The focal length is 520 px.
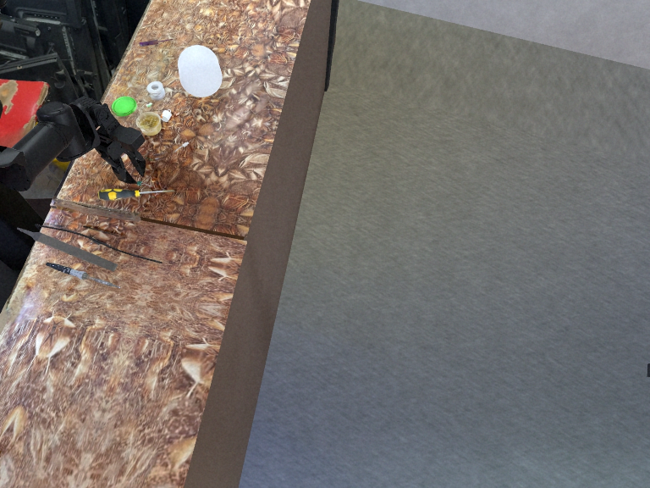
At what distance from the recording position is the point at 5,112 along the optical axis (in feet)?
6.705

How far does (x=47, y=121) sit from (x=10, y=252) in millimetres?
1091

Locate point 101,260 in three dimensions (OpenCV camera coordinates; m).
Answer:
(-0.605, 0.045, 1.423)

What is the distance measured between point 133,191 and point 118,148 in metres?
0.151

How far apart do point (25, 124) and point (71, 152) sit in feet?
3.258

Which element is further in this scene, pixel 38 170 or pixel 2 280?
pixel 2 280

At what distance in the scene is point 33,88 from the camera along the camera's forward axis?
211.1 centimetres

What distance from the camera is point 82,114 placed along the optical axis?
125.4 centimetres

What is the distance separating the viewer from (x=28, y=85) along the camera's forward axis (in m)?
2.113

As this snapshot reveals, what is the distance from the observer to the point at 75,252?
56.37 inches

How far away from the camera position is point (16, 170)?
108.8 centimetres

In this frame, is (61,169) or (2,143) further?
(61,169)

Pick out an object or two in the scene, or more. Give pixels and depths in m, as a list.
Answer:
- green round lid (118, 108): 1.645 m
- grey flat metal file (45, 241): 1.446 m

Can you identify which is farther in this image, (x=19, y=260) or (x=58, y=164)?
(x=58, y=164)

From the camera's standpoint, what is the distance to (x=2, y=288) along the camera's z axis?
7.063 feet

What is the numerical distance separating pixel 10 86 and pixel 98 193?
1.010 metres

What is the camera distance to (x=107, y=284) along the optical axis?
138.3cm

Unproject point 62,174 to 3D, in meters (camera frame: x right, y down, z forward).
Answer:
(-1.327, -0.348, 2.651)
